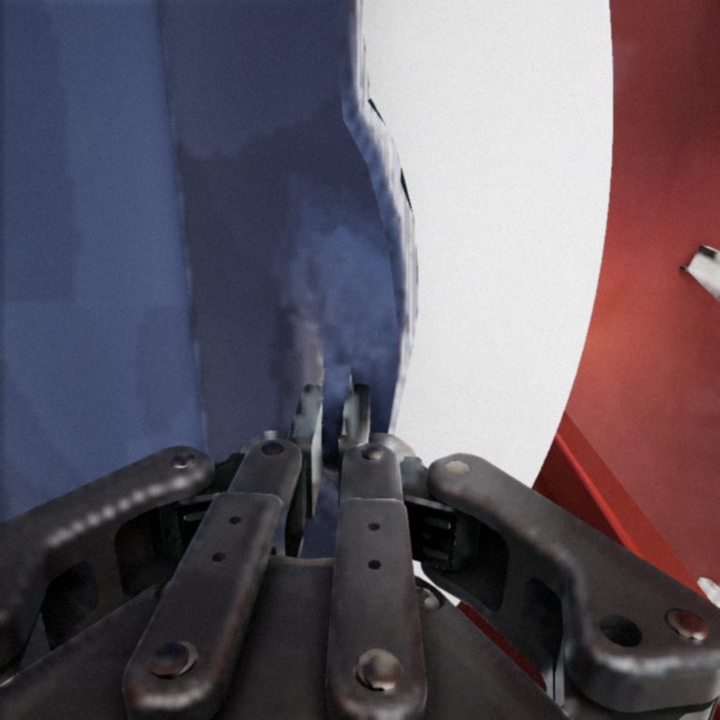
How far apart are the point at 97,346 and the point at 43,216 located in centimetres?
5.9

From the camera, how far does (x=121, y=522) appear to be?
0.105m

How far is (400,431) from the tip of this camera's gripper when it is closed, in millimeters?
111

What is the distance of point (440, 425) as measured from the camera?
0.272 meters

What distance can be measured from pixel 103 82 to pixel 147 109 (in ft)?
0.060

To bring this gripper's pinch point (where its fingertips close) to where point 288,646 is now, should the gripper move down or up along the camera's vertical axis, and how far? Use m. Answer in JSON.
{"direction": "down", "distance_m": 0.024}

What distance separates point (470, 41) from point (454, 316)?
109mm

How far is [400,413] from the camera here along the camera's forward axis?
0.271m

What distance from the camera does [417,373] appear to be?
10.35 inches

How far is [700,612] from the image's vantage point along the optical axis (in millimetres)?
81

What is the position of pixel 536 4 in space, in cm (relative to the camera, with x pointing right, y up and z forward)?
(6.6, 13.2, 20.7)

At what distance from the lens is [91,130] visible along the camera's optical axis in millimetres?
220

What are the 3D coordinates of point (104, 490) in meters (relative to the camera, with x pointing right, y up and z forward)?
(-0.049, -0.025, 0.108)

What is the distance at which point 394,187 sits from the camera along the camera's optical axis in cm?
15.3

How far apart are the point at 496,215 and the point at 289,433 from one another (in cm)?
14.7

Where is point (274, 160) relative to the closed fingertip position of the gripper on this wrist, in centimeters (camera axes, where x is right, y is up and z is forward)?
(-2.0, 8.0, 0.9)

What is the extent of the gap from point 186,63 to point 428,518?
180 millimetres

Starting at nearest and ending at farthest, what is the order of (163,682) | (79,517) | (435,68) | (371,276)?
(163,682), (79,517), (371,276), (435,68)

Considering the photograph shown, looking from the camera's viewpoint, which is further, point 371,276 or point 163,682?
point 371,276

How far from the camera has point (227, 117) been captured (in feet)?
0.625

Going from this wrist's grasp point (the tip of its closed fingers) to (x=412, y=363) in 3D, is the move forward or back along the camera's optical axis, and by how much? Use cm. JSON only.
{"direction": "forward", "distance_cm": 9.2}

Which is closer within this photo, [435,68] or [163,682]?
[163,682]

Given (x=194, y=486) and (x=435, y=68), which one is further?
(x=435, y=68)

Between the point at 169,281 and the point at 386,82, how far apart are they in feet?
0.399

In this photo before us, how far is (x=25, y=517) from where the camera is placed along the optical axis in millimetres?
100

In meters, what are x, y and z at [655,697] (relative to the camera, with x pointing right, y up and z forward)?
(0.040, -0.045, 0.075)

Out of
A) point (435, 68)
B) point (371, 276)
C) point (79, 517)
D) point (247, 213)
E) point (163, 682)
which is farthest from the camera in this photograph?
point (435, 68)
